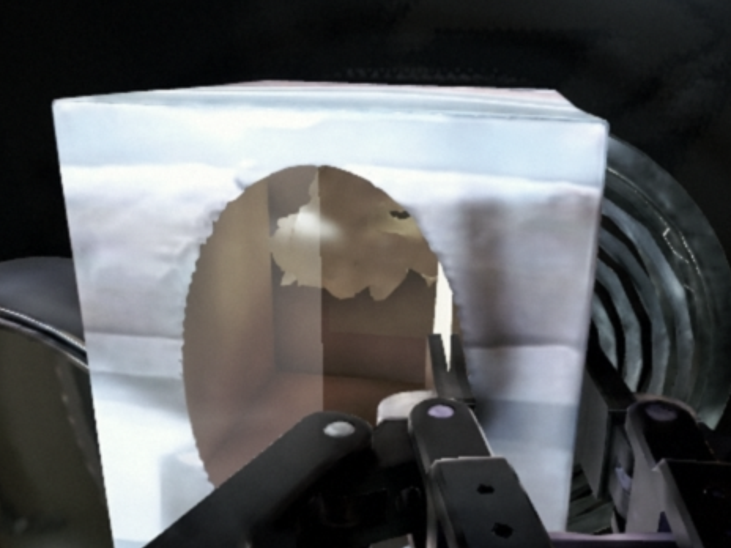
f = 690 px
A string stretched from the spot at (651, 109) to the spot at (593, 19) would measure 5 centimetres.
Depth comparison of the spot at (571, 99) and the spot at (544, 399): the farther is the spot at (571, 99).
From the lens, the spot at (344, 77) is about 32 centimetres away.
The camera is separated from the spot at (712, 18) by 28 centimetres.
